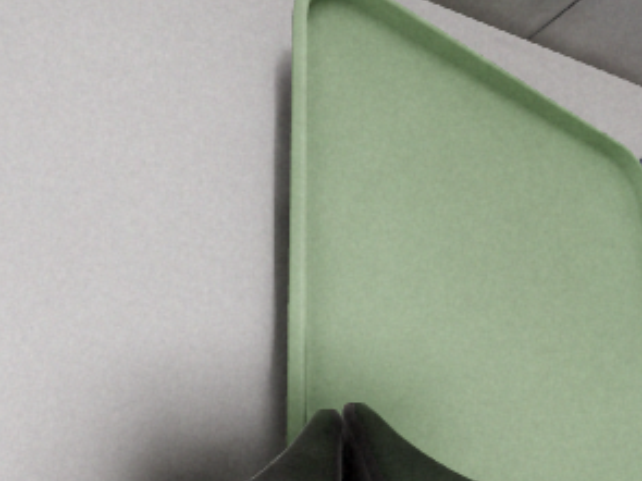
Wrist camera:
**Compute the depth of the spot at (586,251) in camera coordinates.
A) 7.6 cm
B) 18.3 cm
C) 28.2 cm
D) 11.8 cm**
C) 28.2 cm

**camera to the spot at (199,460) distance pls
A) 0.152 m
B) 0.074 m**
A) 0.152 m

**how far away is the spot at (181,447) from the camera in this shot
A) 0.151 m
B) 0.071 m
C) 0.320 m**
A) 0.151 m

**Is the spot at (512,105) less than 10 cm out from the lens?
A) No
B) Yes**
A) No

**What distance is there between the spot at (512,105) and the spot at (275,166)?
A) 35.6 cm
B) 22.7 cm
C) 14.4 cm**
C) 14.4 cm

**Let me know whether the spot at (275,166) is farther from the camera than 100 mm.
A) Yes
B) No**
A) Yes

